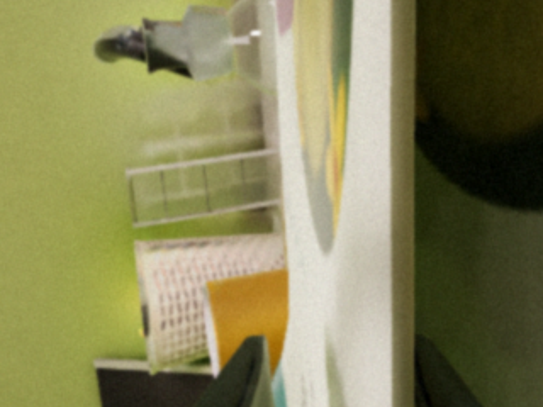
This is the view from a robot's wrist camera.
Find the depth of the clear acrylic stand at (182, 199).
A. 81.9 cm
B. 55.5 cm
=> B.
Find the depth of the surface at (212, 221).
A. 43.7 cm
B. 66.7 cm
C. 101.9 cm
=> B.
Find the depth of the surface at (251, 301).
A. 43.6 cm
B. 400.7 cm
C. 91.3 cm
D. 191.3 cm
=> A.
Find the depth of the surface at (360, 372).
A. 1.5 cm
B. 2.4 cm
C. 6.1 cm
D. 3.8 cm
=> C.
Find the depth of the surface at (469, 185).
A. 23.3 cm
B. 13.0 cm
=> B.
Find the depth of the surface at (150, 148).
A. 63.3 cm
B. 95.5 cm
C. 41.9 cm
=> A.
